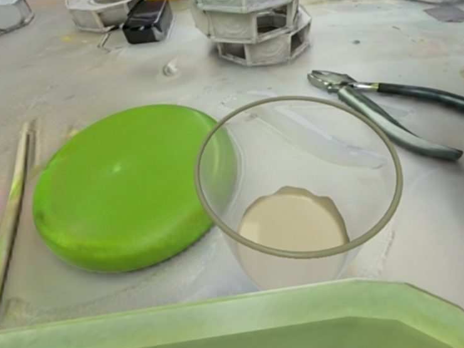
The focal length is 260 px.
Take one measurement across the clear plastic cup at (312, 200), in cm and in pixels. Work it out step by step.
True span ≈ 8.3 cm
Edge pixels: (251, 102), (351, 262)
Apparent span = √((351 − 251)² + (262 − 102)²) = 189 px
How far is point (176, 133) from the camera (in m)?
0.217
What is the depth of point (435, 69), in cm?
28.2
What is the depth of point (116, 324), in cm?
6.2
